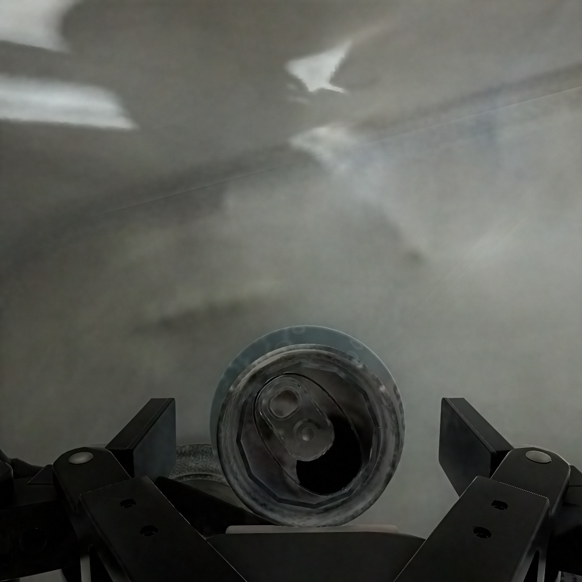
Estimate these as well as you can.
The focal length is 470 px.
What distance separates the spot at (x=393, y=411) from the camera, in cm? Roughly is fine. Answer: 14 cm
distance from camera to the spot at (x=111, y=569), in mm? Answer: 66 mm
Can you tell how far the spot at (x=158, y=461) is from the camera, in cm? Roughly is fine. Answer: 13 cm
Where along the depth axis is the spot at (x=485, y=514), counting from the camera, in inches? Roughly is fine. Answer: 3 in
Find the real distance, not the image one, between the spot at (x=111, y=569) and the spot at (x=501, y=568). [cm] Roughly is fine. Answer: 5 cm
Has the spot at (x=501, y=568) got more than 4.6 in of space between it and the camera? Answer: no
